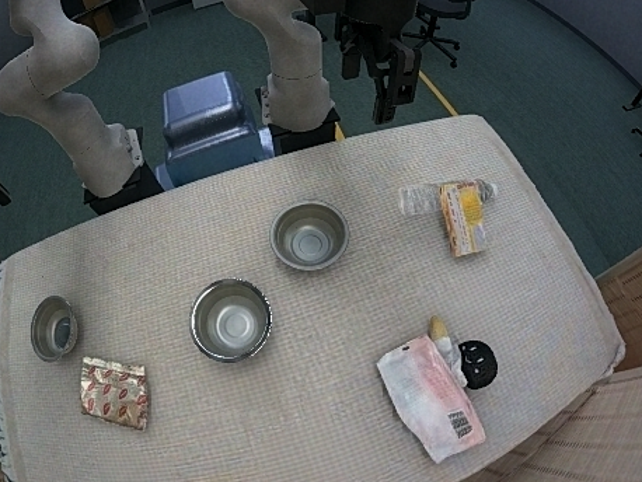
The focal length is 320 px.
Q1. The clear plastic bottle at <412, 195> to the foil packet at <100, 380>, how far?
A1. About 66.7 centimetres

Q2. Find the depth of the yellow box at <464, 209>.
A2. About 54.1 centimetres

Q3. Roughly how far is the yellow box at <464, 209> from the steel bowl at <226, 308> in the actual scene?
A3. About 46.2 centimetres

Q4. Find the distance between the point at <238, 400> and the camera.
A4. About 45.1 centimetres

